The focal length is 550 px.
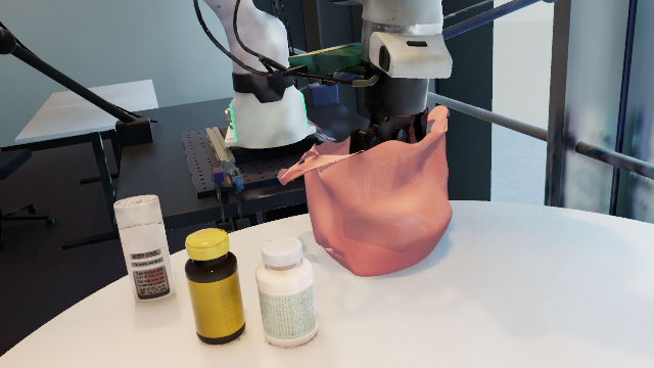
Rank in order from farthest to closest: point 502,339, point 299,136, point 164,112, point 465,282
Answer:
point 164,112 → point 299,136 → point 465,282 → point 502,339

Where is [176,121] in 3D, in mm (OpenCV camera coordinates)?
(-422, -176, 1541)

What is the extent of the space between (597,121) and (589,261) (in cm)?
93.3

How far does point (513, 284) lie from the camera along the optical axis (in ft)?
1.975

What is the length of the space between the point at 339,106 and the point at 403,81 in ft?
3.065

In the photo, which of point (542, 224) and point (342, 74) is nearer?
point (542, 224)

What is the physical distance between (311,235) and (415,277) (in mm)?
177

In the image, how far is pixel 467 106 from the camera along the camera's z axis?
1.912 m

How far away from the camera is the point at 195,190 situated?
0.976 m

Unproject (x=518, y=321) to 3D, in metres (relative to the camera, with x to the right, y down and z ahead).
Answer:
(0.188, 0.135, 0.540)

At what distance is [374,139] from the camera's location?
0.605 m

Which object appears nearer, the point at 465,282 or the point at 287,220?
the point at 465,282

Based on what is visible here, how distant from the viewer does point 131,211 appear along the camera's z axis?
0.578m

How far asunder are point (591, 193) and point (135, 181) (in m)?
1.184

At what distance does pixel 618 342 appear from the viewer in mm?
499

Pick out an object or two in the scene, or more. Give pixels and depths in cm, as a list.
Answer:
- white container [151,275]: 60.7 cm
- bottle [228,314]: 52.5 cm
- salmon-pink bag [385,225]: 58.2 cm

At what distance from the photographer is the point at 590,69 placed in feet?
4.529

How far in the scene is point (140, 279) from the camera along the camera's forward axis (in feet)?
1.989
